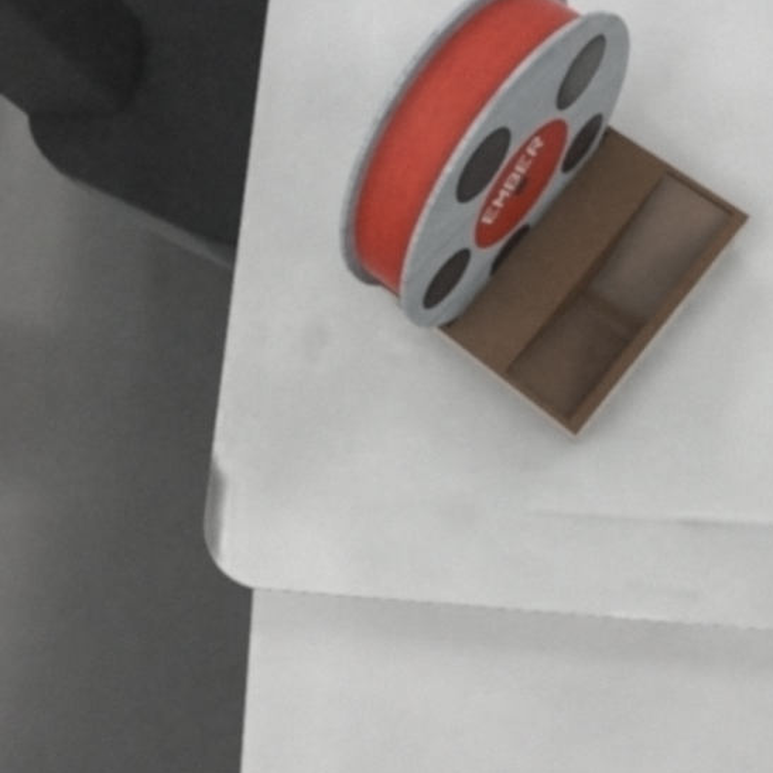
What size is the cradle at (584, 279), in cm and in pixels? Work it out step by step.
True size ~ 15.5 cm
Opposite edges: (500, 387), (674, 167)
Size in the image = sqrt((674 - 500)**2 + (387 - 167)**2) = 280 px
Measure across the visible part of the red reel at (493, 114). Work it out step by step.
True size ~ 15.9 cm
Opposite edges: (360, 282), (577, 11)
Size in the image = sqrt((577 - 360)**2 + (282 - 11)**2) = 347 px
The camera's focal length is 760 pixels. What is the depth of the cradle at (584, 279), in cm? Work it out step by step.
Depth = focal length * true size / size in the image = 760 * 15.5 / 280 = 42.1 cm
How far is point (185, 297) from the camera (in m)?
1.335
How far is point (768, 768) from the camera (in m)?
0.426
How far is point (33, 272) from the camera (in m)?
1.393
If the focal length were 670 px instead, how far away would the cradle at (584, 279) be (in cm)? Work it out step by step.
Depth = focal length * true size / size in the image = 670 * 15.5 / 280 = 37.1 cm
